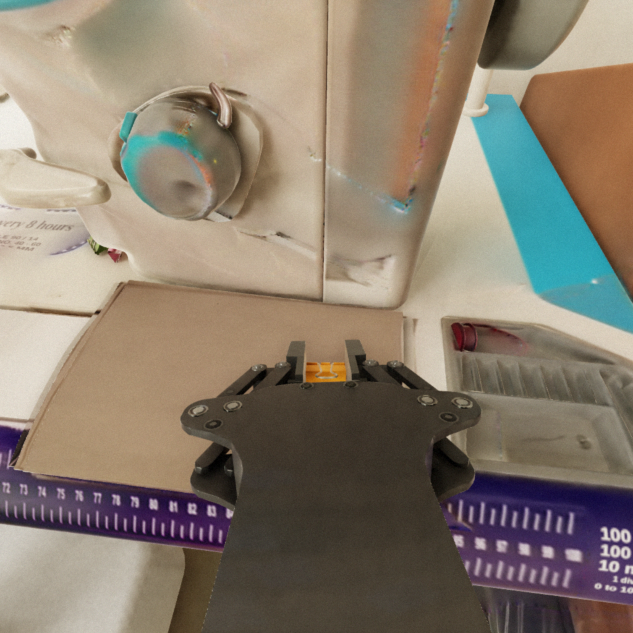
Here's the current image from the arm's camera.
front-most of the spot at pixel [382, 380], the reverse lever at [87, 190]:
the spot at pixel [382, 380]
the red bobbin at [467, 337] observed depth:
22.3 centimetres
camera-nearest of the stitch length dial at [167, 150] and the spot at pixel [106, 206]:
the stitch length dial at [167, 150]
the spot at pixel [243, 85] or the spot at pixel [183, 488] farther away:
the spot at pixel [183, 488]
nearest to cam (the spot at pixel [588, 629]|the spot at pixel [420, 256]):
the spot at pixel [420, 256]
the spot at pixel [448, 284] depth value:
26.1 centimetres
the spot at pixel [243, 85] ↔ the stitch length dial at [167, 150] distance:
4.0 centimetres
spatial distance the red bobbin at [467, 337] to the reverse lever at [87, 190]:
21.5 centimetres
